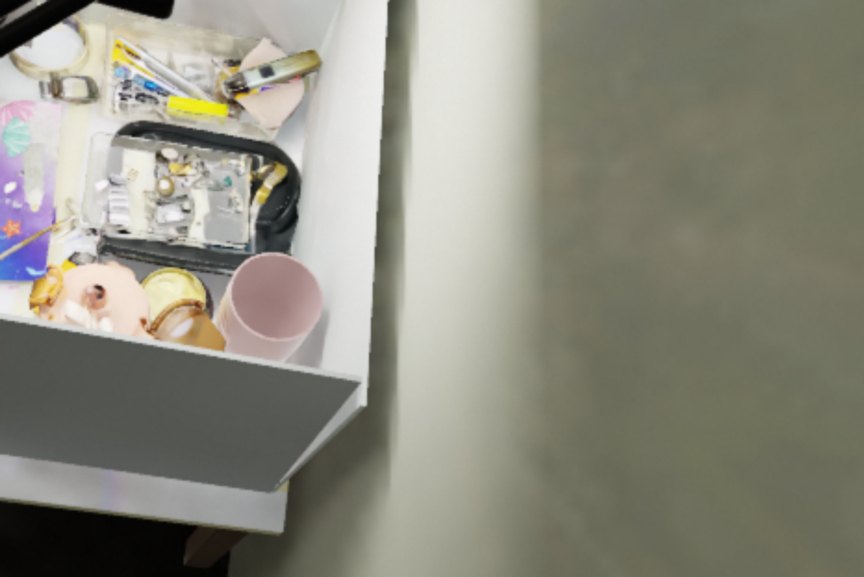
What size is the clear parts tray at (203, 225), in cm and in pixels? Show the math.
Actual span ~ 17.1 cm
Opposite edges: (85, 178), (250, 200)
Apparent span = sqrt((250 - 85)**2 + (200 - 178)**2) = 166 px
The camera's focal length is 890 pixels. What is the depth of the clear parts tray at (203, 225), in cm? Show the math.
Depth = focal length * actual span / apparent span = 890 * 17.1 / 166 = 91.7 cm
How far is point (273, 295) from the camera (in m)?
0.802
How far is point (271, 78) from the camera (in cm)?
95.2
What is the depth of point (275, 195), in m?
0.975
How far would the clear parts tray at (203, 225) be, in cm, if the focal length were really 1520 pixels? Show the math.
Depth = focal length * actual span / apparent span = 1520 * 17.1 / 166 = 156.6 cm
